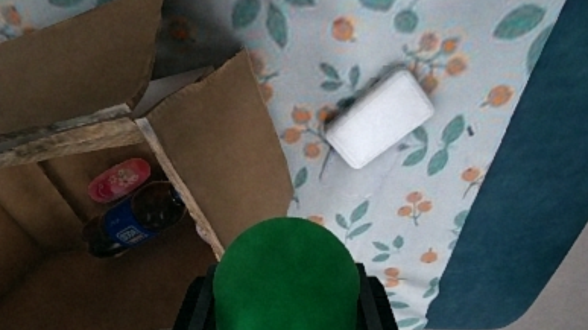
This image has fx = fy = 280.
<question>Where does the pink floral package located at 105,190 sit, left or right, with respect to the gripper?</question>
<answer>left</answer>
<question>alignment move for the white rounded block located at 388,110 (inches)?</question>
<answer>right by 4.1in, up by 0.7in</answer>
<question>What's the sideways correction so the jaws line up with the bottle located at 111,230 (inches)?</question>
<answer>left by 8.1in</answer>
